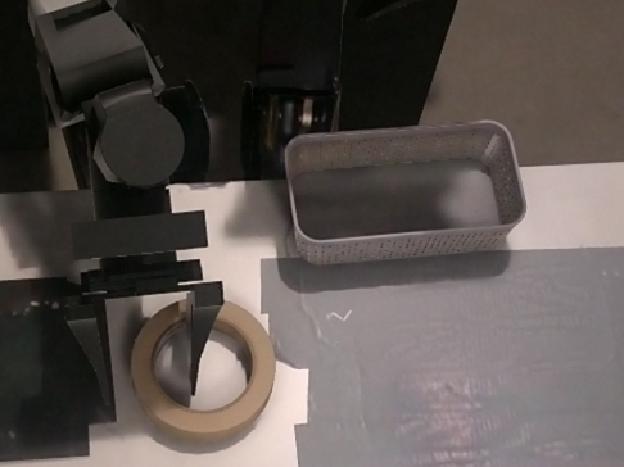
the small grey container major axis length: 0.6 feet
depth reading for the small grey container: 4.3 feet
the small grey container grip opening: 0.3 feet
